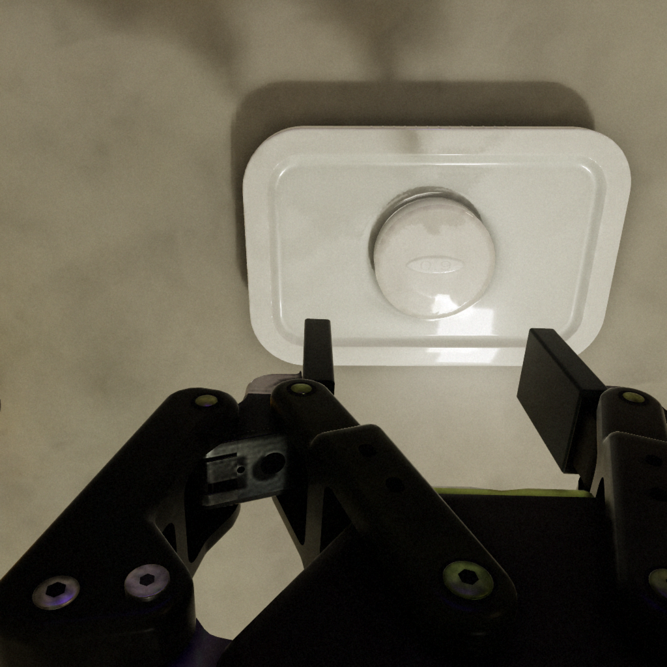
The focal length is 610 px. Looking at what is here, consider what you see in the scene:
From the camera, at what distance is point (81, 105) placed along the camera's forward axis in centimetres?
26.7

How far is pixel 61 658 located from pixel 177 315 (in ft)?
0.815

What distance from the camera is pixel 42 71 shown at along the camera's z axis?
0.857 ft

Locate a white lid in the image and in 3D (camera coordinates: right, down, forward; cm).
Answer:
(493, 229), at (6.8, -4.4, 25.8)

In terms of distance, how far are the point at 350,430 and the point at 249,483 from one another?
0.098 ft

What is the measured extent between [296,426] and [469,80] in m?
0.208

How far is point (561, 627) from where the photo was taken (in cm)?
7.4

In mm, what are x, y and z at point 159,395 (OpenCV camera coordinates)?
(-93, 33, 328)

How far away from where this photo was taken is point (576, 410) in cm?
13.4

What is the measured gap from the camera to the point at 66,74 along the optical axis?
0.859ft

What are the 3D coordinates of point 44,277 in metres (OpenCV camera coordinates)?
(-0.142, -0.028, 0.300)

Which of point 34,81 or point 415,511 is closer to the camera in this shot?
point 415,511

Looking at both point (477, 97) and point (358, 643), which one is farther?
point (477, 97)

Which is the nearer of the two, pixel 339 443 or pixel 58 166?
pixel 339 443

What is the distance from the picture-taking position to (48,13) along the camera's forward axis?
0.252 metres

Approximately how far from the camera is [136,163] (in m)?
0.277

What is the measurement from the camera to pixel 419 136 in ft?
0.790
